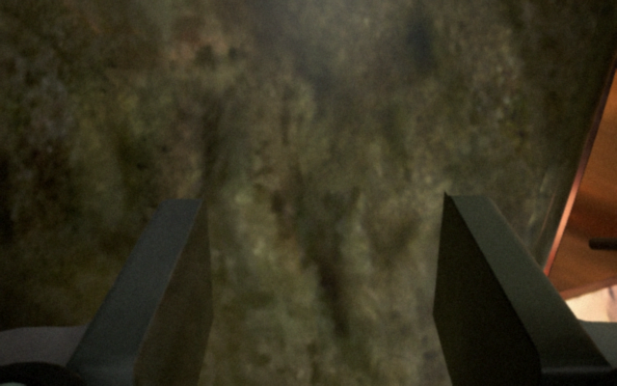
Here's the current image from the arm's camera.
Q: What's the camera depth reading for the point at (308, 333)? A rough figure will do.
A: The camera is 26 cm from the point at (308, 333).
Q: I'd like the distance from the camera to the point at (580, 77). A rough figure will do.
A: Around 27 cm.
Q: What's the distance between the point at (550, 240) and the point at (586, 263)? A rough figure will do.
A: They're about 102 cm apart.
